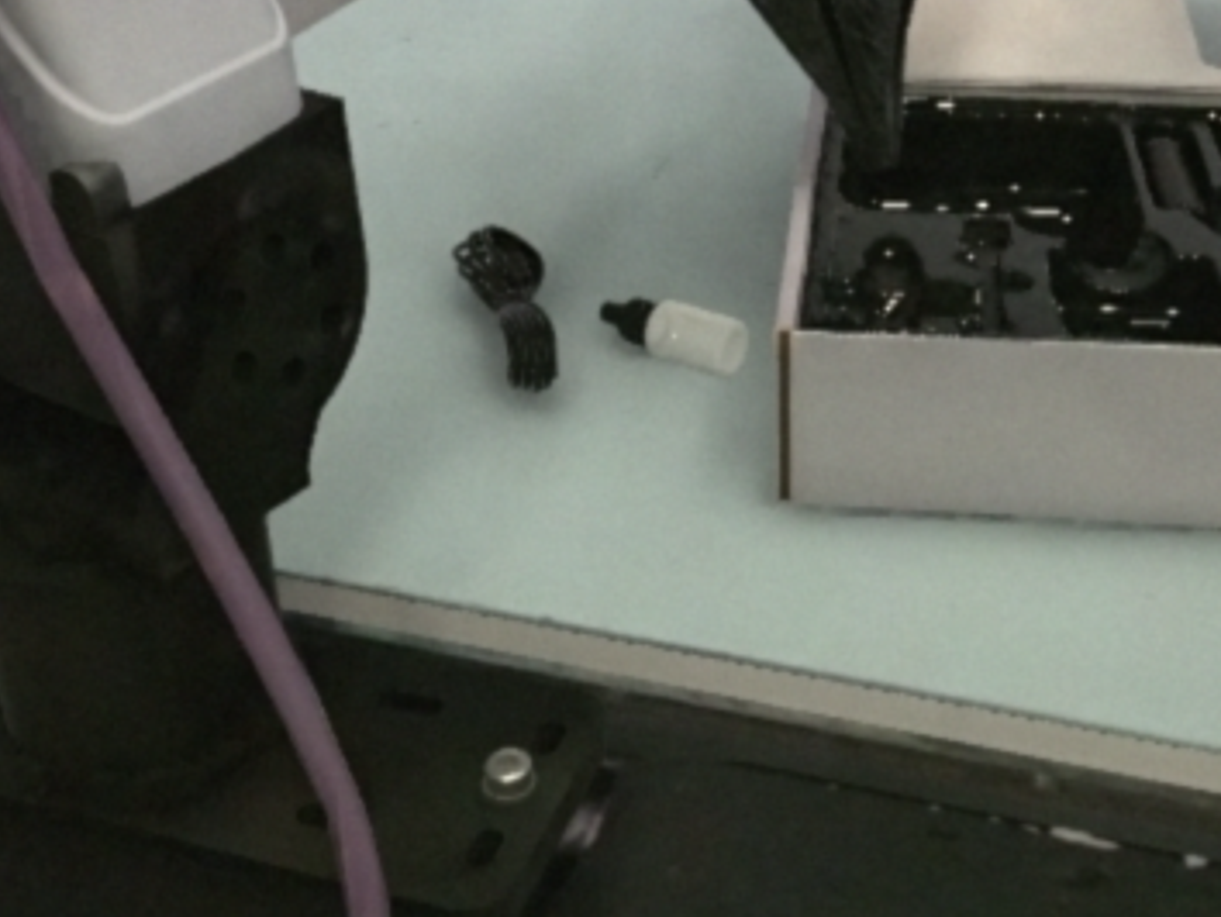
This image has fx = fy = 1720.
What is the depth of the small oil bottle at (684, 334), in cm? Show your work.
Physical size ≈ 3.4 cm
Endpoints: (649, 324), (744, 353)
Size in pixels = √((744 − 649)² + (353 − 324)²) = 99 px
Depth = focal length × physical size ÷ size in pixels = 1720 × 3.4 ÷ 99 = 59.1 cm
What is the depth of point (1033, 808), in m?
0.43
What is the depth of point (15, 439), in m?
0.36
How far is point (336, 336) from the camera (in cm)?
35.8
